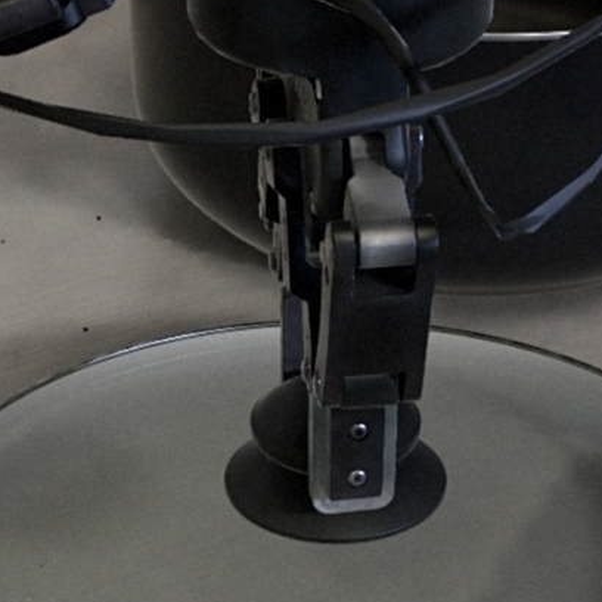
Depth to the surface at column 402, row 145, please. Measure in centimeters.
61.2 cm
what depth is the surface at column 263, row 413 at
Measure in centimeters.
69.0 cm
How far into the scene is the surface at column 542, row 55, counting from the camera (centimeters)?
56.2 cm
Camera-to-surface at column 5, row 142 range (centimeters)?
98.8 cm
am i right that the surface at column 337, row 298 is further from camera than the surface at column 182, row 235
No
